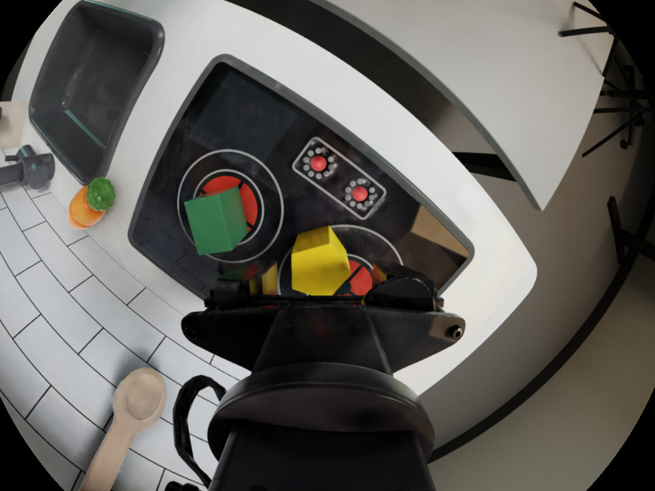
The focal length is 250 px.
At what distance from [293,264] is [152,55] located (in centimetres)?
21.4

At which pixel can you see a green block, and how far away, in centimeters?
[212,229], 14.3 centimeters

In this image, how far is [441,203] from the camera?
0.599ft

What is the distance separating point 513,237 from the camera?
0.636ft

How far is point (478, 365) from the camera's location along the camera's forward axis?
1.039 meters

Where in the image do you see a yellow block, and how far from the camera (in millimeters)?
[312, 276], 154 millimeters

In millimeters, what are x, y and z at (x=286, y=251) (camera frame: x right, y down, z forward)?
(-32, 5, 191)

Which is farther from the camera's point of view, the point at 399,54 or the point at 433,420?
the point at 433,420

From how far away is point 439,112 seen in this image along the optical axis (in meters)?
0.636

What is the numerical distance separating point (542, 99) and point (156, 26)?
50.6cm

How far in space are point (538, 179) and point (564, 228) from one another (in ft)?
2.972

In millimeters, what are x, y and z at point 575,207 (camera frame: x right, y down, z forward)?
(1171, -177, 738)

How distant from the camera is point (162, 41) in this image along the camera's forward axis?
12.4 centimetres

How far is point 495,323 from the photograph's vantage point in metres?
0.231

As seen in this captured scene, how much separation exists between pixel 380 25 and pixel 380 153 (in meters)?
0.215

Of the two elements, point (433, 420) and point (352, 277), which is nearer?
point (352, 277)

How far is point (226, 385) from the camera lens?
18.8cm

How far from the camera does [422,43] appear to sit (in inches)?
8.84

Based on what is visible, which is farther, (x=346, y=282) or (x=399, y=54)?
(x=399, y=54)

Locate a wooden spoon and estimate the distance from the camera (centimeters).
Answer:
(145, 399), 11.4 centimeters
